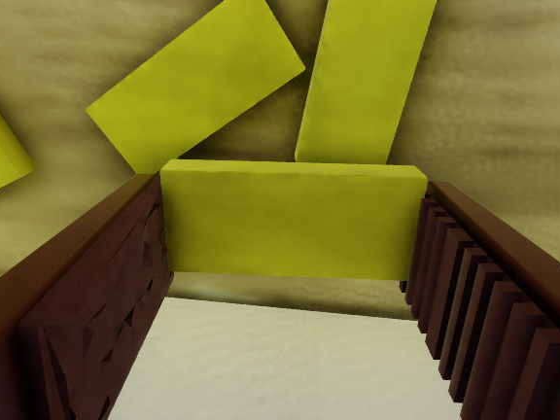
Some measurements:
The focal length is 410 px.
What's the camera's distance to the yellow domino at (268,208)? In inches, please. Roughly is fine.
3 inches.
Give the depth of point (116,137) relative to the camera. In inches, please. Roughly is fine.
4 inches.
Does the camera see point (42,293) at a greater distance than point (254,219)? (Y/N)
N.
For this image, is point (523,33) less than 7 inches away from the camera? (Y/N)
Y.
how far is point (116,137) from point (523,33) in real life
In inches, please. Roughly is fine.
4 inches.
Give the depth of point (398,205) relative to the camera. In inches, please. Roughly is fine.
3 inches.
